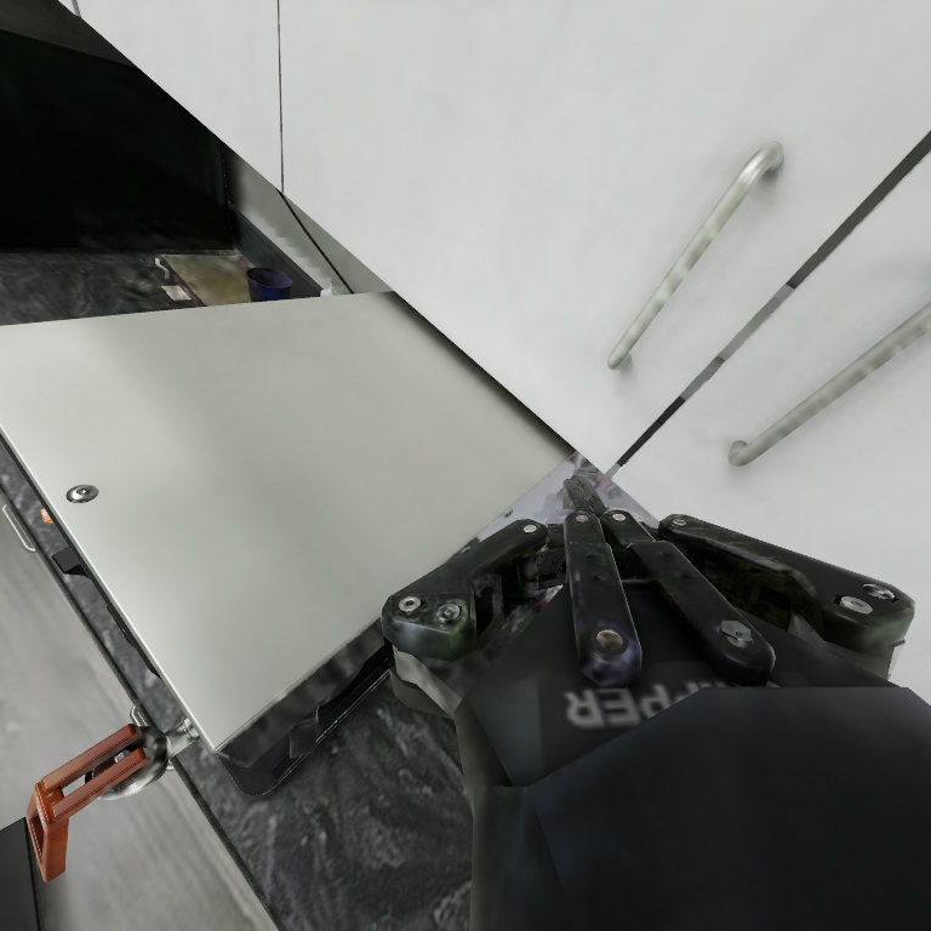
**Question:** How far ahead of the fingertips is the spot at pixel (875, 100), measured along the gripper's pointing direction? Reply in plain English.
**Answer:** Along the gripper's pointing direction, the spot at pixel (875, 100) lies ahead of the fingertips by 14 mm.

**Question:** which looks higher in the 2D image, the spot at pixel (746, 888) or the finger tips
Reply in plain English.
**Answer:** The finger tips are higher in the 2D image.

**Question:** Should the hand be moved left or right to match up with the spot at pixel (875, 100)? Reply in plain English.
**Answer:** The spot at pixel (875, 100) lies to the gripper's right.

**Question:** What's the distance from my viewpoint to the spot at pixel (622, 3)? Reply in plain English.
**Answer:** The range from the camera to the spot at pixel (622, 3) is 161 mm.

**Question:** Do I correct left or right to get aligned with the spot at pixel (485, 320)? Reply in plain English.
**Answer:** Relative to the end effector, the spot at pixel (485, 320) falls on the left.

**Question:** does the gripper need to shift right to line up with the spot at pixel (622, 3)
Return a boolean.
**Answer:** true

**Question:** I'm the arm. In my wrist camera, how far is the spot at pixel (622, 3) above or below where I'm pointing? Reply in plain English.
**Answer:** Measured in the wrist cam image, the spot at pixel (622, 3)'s vertical distance from the end effector's aim line is 210 mm up.

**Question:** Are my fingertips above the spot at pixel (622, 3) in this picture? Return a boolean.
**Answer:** False.

